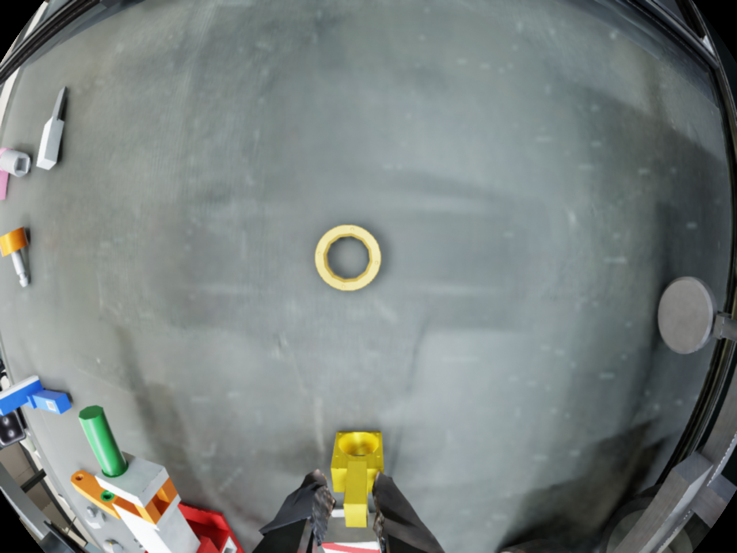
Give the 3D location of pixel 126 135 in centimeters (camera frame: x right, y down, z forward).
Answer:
(-13.1, -7.6, 10.7)

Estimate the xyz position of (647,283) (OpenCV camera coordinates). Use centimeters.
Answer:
(16.2, 0.4, 11.6)

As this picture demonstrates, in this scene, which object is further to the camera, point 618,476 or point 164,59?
point 618,476

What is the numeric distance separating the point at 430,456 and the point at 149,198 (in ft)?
0.625

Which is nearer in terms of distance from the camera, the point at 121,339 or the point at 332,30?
the point at 332,30

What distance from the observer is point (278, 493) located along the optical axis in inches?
5.24

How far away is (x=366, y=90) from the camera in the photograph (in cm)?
10.6

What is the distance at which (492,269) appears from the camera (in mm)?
116

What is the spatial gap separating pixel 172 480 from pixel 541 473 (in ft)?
0.801

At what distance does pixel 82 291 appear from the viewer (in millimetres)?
119

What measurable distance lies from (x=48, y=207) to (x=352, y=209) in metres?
0.219

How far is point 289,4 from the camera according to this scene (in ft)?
0.324

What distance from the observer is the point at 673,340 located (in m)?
0.100

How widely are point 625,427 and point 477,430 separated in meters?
0.127

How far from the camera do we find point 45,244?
0.377 feet

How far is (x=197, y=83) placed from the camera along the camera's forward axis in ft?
0.344
